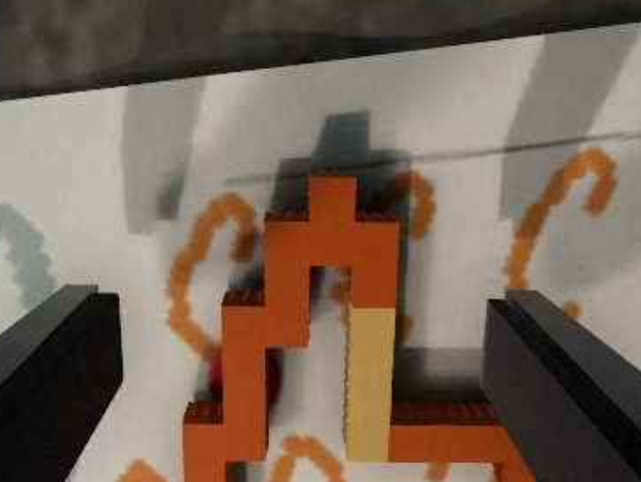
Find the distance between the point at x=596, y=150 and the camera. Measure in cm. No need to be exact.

Around 9cm.

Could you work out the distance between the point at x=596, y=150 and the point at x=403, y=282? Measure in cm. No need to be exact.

Roughly 3cm.

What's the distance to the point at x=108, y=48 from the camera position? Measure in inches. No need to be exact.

3in or so.

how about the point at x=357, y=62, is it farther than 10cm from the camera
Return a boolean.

False

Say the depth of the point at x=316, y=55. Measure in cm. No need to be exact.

It's roughly 9cm from the lens.

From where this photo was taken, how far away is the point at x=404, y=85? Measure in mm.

I'd say 89mm.

